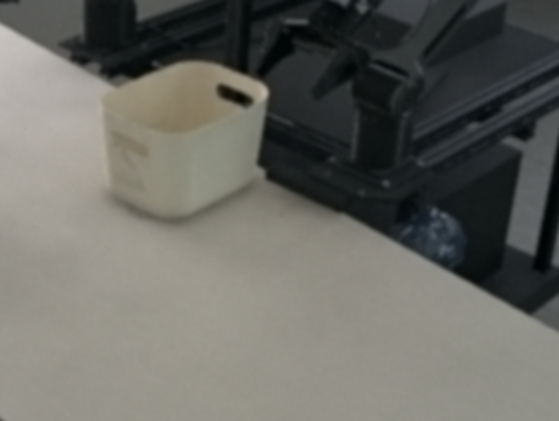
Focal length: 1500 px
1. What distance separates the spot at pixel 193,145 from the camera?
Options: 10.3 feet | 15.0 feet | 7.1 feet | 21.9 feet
7.1 feet
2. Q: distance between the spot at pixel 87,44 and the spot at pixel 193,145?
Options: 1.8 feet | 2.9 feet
1.8 feet
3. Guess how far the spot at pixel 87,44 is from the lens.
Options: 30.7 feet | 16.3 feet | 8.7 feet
8.7 feet
